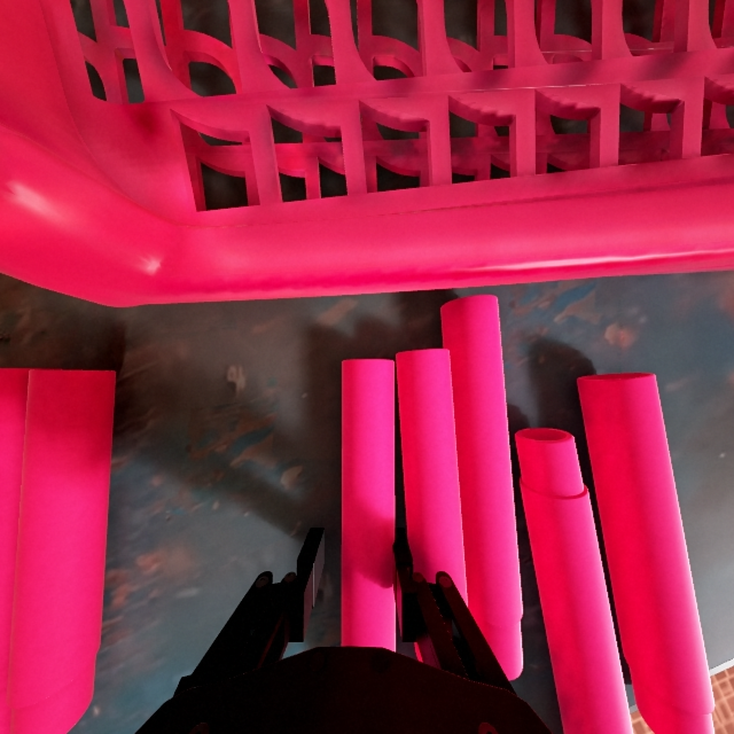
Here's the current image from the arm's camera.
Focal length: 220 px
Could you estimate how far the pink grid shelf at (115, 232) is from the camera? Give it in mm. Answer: ~60 millimeters
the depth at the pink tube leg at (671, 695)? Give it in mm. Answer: ~95 millimeters
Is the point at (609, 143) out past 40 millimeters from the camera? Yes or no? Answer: yes
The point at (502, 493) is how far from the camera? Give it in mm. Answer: ~94 millimeters
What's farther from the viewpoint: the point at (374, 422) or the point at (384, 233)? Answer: the point at (374, 422)
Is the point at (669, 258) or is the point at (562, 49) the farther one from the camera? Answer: the point at (562, 49)
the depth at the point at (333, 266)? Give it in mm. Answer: ~73 millimeters
